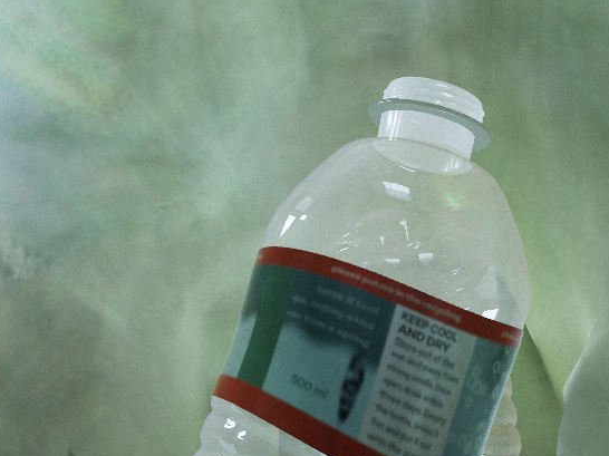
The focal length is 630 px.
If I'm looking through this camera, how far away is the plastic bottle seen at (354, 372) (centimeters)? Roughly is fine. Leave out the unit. 13
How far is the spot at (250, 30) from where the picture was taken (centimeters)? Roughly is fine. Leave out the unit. 15
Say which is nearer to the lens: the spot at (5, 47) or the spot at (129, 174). spot at (5, 47)
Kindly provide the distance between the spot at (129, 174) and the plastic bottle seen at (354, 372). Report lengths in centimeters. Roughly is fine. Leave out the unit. 7
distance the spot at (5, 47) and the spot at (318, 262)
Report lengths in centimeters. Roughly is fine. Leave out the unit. 8
